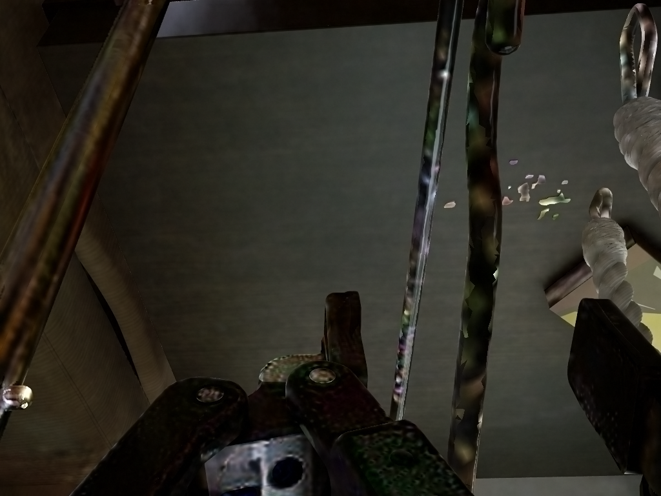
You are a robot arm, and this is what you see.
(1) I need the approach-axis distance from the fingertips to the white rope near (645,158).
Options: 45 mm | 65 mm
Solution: 65 mm
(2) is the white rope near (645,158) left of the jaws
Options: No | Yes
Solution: No
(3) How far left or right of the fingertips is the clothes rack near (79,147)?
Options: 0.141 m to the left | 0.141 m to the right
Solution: 0.141 m to the left
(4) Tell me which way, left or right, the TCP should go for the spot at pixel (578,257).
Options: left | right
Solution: right
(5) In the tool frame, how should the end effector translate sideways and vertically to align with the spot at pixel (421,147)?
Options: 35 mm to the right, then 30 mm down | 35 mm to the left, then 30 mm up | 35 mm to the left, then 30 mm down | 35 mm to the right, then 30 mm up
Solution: 35 mm to the right, then 30 mm down
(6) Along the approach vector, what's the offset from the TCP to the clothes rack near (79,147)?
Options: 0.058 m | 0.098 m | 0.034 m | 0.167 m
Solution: 0.167 m
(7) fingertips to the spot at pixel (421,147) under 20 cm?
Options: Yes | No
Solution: No
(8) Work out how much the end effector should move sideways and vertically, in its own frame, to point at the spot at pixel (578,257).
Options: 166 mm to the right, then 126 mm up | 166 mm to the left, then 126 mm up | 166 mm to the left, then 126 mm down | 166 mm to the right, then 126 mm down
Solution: 166 mm to the right, then 126 mm down
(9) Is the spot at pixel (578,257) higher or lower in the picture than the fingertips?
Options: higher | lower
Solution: higher
